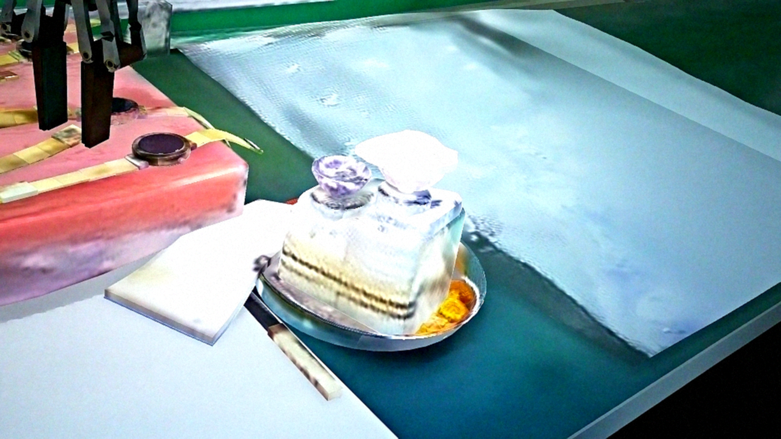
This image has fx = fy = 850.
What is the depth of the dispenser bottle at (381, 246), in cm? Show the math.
Physical size ≈ 11.6 cm
Endpoints: (286, 225), (455, 263)
Size in pixels = √((455 - 286)² + (263 - 225)²) = 173 px
Distance from the camera = focal length × physical size / size in pixels = 850 × 11.6 / 173 = 57.0 cm
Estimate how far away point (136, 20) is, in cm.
54.4
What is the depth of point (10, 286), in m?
0.508
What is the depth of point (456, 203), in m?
0.552
